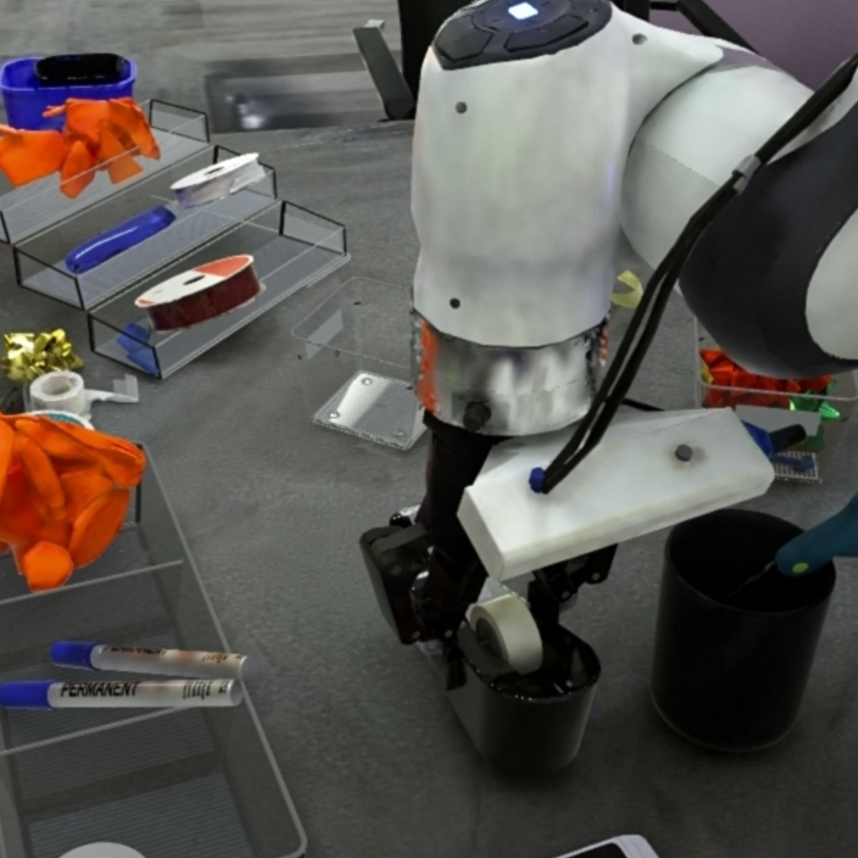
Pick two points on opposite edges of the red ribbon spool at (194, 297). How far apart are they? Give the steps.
Real span: about 9.0 cm
Opposite edges: (148, 316), (255, 273)
Span in the image = sqrt((255 - 148)^2 + (316 - 273)^2) = 115 px
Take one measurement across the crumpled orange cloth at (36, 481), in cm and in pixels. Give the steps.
Real span: about 9.1 cm
Opposite edges: (15, 560), (53, 420)
Span in the image = sqrt((53 - 15)^2 + (560 - 420)^2) = 145 px
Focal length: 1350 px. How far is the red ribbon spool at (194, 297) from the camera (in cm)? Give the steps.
Depth = focal length * real span / span in the image = 1350 * 9.0 / 115 = 105.7 cm
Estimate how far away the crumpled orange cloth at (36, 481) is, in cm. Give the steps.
Depth = focal length * real span / span in the image = 1350 * 9.1 / 145 = 84.7 cm
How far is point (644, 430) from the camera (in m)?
0.58
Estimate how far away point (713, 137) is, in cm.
52.2
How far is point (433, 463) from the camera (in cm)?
64.1
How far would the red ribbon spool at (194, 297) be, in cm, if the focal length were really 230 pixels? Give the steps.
Depth = focal length * real span / span in the image = 230 * 9.0 / 115 = 18.0 cm
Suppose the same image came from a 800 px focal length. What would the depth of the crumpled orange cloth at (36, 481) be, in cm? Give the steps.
Depth = focal length * real span / span in the image = 800 * 9.1 / 145 = 50.2 cm
